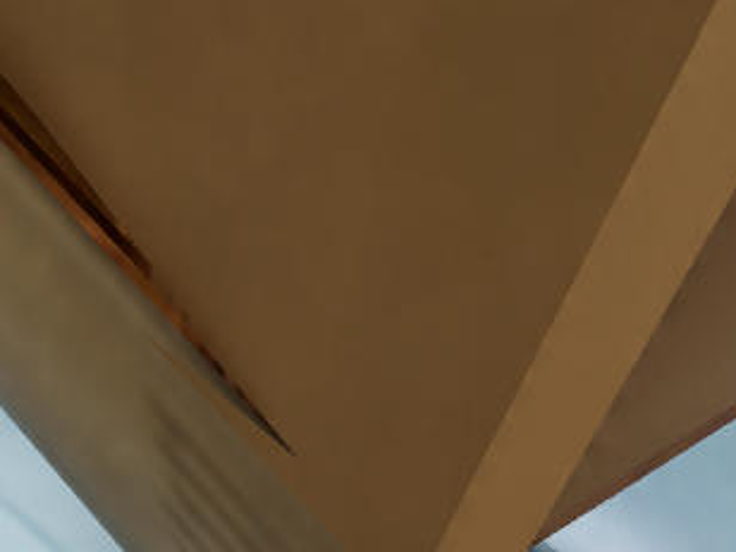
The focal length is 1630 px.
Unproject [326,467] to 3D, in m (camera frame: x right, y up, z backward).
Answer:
(-0.002, -0.011, -0.092)

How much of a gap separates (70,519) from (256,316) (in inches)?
4.58

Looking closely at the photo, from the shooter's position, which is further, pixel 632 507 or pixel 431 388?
pixel 632 507

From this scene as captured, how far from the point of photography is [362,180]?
0.270 ft

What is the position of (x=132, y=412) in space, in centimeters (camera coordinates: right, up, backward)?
(-1.8, -1.0, -12.3)

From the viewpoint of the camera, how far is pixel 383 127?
3.14 inches

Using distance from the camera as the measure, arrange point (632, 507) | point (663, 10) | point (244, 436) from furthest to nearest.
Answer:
point (632, 507)
point (244, 436)
point (663, 10)

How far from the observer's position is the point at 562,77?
0.070m

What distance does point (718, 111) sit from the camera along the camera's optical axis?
0.066m

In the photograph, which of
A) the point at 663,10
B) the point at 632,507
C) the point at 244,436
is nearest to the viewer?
the point at 663,10

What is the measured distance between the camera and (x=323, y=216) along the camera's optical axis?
0.282 feet

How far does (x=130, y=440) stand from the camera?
13.0 cm

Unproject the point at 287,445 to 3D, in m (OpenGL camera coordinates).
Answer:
(-0.005, -0.010, -0.095)

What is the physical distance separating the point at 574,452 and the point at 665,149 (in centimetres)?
1.8

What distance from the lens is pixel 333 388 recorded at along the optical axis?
8.9 centimetres

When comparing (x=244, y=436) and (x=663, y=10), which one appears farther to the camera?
(x=244, y=436)

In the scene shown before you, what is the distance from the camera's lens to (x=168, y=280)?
10.1 centimetres

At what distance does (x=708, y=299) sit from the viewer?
88mm

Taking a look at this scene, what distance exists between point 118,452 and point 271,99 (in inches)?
2.28

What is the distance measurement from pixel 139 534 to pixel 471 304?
0.082 m

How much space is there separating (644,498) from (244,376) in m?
0.060
